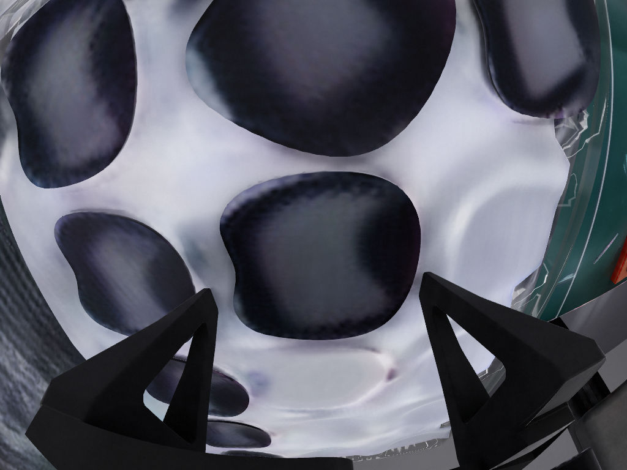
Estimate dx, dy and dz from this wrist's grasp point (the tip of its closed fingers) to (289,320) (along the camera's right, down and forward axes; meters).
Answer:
(-0.013, 0.015, 0.010)

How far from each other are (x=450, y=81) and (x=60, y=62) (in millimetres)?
143

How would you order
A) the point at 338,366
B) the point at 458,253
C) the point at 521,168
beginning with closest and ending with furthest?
1. the point at 521,168
2. the point at 458,253
3. the point at 338,366

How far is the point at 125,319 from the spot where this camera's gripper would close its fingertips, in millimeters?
106

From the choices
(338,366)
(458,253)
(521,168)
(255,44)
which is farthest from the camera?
(338,366)

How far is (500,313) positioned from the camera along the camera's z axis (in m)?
0.065

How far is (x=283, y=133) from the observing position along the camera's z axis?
0.264 ft

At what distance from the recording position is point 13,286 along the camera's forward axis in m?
0.148

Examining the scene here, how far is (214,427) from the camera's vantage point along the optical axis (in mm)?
200

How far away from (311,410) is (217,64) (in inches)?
8.52

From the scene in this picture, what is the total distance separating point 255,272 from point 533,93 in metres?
0.133

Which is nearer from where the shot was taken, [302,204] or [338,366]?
[302,204]

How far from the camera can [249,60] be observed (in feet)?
0.231

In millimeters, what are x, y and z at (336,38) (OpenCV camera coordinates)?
(7, -58, 68)

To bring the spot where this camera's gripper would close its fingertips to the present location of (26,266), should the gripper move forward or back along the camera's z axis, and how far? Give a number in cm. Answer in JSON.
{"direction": "forward", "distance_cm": 5.3}

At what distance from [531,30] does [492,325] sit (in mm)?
107

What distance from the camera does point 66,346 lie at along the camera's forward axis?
198 mm

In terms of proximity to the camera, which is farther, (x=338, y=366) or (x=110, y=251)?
(x=338, y=366)

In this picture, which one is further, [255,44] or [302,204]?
[302,204]

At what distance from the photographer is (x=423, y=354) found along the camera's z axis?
15.2 cm

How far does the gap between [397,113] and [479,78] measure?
38mm

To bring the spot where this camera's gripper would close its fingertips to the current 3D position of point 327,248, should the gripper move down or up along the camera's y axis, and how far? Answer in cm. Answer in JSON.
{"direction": "up", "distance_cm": 1.9}

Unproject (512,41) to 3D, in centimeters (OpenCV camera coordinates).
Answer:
(7.2, -7.0, 6.6)

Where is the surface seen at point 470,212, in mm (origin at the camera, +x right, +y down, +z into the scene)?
(65, -9, 104)

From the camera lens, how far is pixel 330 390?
0.171 meters

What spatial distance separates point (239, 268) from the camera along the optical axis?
4.31 inches

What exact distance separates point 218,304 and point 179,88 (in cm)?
9.1
